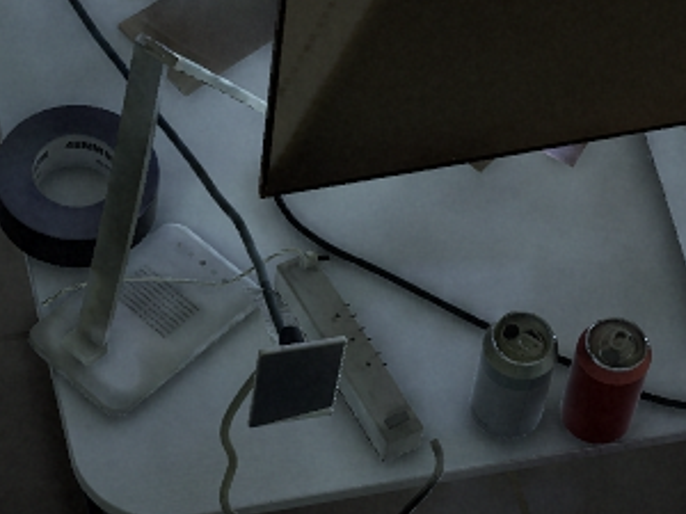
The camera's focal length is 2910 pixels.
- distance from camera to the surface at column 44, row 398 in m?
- Close to 3.45 metres.
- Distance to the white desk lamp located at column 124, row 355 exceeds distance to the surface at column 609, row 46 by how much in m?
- 0.51 metres, approximately.
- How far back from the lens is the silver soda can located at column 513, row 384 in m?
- It's about 2.51 metres away.
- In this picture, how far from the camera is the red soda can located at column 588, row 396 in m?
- 2.53 metres, roughly.
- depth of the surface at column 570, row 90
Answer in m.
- It's 2.11 metres away.
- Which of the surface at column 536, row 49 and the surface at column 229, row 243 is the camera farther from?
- The surface at column 229, row 243 is farther.
